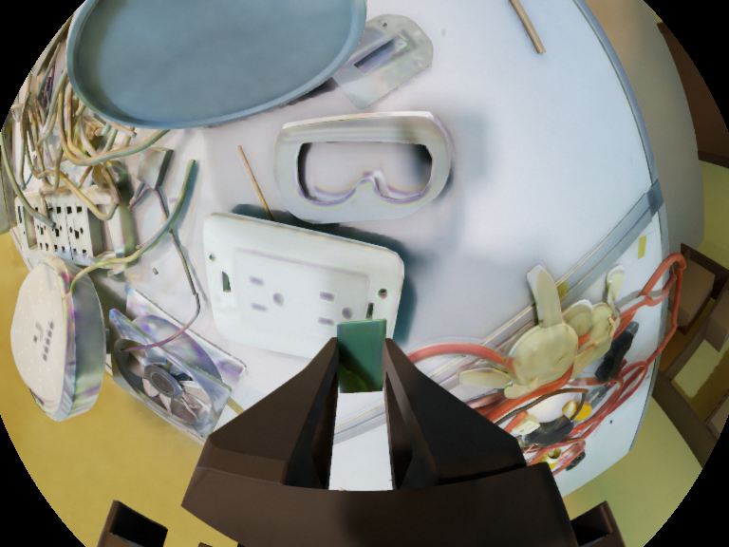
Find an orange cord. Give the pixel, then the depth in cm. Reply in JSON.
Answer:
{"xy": [494, 405], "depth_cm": 19.5}

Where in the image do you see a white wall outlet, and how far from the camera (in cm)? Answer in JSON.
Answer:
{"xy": [309, 276], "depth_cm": 13.5}

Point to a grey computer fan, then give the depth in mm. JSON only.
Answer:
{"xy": [145, 376], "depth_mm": 177}

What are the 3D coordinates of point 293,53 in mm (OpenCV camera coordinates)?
(-28, -86, 78)

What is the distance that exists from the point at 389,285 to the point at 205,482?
119 millimetres

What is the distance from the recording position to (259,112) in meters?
0.117

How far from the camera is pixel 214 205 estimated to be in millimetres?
141

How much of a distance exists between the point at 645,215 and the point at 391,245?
23.7cm

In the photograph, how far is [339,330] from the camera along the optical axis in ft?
0.358

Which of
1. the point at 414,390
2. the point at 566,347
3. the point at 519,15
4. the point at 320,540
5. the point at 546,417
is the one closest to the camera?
the point at 320,540

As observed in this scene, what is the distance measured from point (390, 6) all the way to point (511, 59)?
75 millimetres

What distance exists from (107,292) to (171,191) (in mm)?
134

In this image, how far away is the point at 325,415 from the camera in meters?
0.092

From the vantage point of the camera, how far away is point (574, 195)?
0.141m

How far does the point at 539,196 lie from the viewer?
0.142 meters

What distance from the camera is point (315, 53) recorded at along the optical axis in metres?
0.081

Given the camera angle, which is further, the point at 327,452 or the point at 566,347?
the point at 566,347

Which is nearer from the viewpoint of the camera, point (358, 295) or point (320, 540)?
point (320, 540)

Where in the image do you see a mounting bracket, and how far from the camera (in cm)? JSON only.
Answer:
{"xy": [414, 35], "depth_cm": 10.2}

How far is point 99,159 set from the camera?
0.094m

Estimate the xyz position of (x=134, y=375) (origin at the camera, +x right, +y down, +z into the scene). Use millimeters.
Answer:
(-235, 104, 190)
